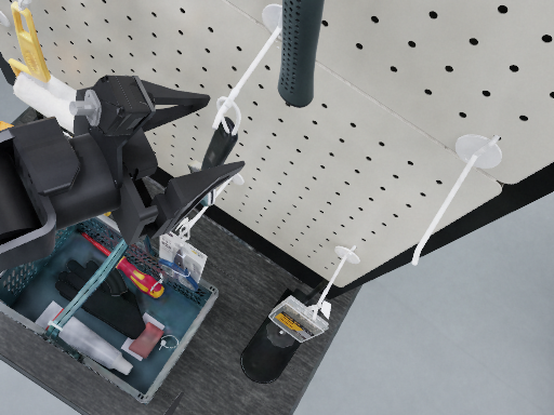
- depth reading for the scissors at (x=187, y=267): 77.4 cm.
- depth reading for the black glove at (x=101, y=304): 92.3 cm.
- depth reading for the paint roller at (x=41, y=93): 50.2 cm.
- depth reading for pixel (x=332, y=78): 41.1 cm.
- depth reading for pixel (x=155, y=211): 34.6 cm.
